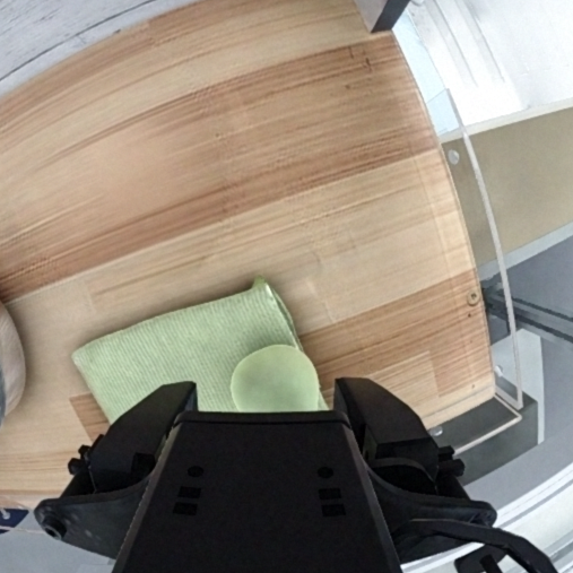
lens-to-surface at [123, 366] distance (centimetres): 16.0
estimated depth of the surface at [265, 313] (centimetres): 15.3
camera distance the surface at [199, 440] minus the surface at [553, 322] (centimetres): -39.7
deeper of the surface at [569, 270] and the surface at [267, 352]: surface at [569, 270]
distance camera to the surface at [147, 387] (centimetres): 16.2
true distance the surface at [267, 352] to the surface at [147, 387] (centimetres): 6.7
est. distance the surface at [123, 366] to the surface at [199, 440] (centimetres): 13.1
